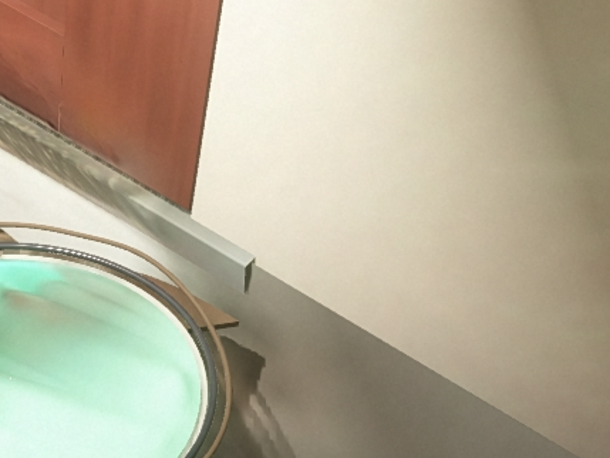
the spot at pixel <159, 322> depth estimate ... 75 centimeters.
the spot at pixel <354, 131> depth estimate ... 68 centimeters.
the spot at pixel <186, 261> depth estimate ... 81 centimeters.
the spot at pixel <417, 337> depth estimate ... 72 centimeters.
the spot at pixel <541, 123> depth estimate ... 60 centimeters.
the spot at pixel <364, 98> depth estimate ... 66 centimeters.
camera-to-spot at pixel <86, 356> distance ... 70 centimeters.
